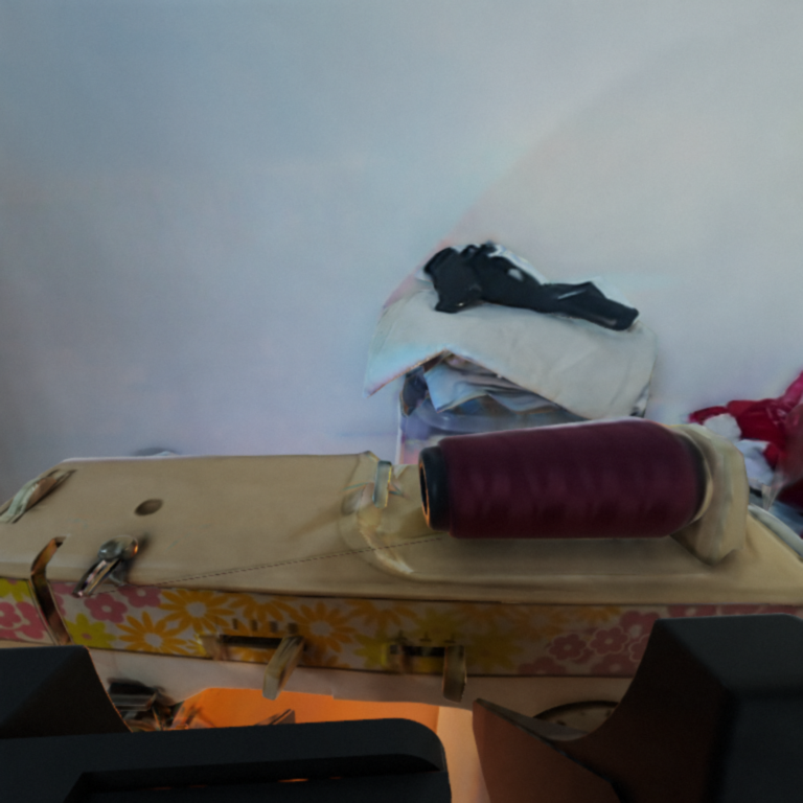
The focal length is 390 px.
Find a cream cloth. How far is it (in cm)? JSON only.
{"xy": [512, 339], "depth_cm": 33.4}
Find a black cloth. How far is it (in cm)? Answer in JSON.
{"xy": [455, 265], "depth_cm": 42.8}
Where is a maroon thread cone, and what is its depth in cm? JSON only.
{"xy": [575, 469], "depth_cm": 15.6}
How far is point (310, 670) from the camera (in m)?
0.160
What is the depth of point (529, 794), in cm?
8.6
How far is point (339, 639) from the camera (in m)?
0.152
